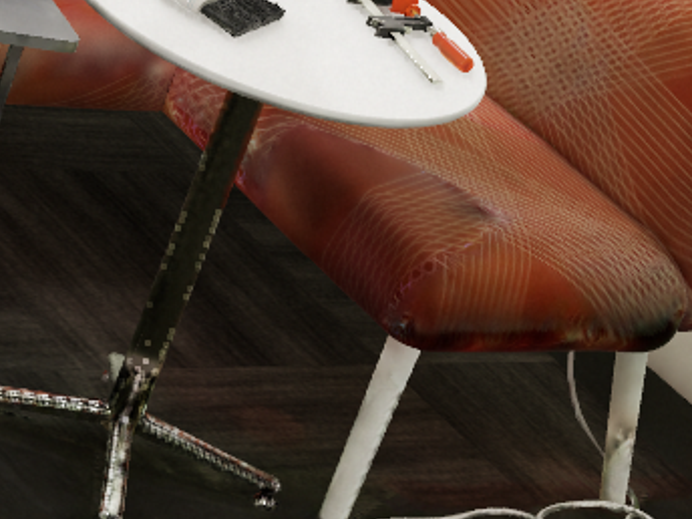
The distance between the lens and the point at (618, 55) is 16.6 ft.
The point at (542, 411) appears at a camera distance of 17.9 ft.
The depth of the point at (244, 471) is 15.7 ft.
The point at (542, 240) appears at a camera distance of 15.9 ft.
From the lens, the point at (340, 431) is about 16.8 ft away.
